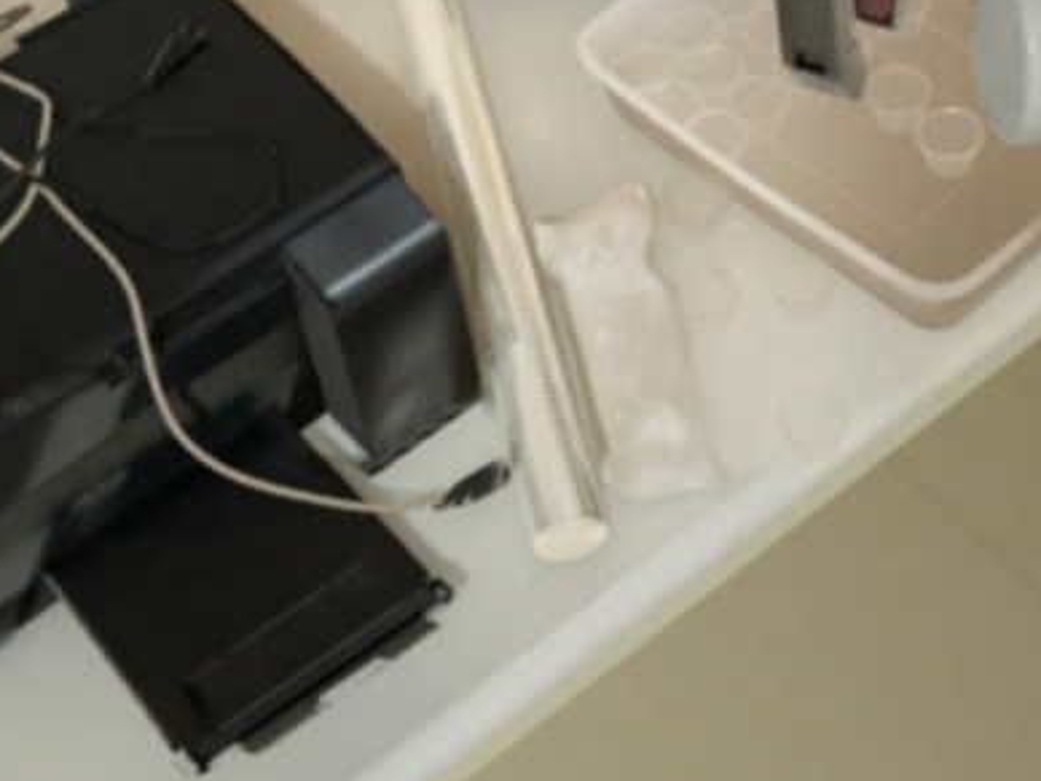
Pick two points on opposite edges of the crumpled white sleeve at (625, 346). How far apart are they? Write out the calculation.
Actual size ~ 7.0 cm
Edge pixels: (574, 360), (681, 332)
Size in the image = sqrt((681 - 574)**2 + (360 - 332)**2) = 111 px
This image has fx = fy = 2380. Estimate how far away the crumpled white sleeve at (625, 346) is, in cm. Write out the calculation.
Distance = focal length * actual size / size in the image = 2380 * 7.0 / 111 = 150.1 cm
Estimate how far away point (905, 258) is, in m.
1.534
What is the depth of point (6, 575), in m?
1.393
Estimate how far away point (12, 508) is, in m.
1.366
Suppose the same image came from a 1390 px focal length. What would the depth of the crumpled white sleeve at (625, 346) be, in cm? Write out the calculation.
Distance = focal length * actual size / size in the image = 1390 * 7.0 / 111 = 87.7 cm
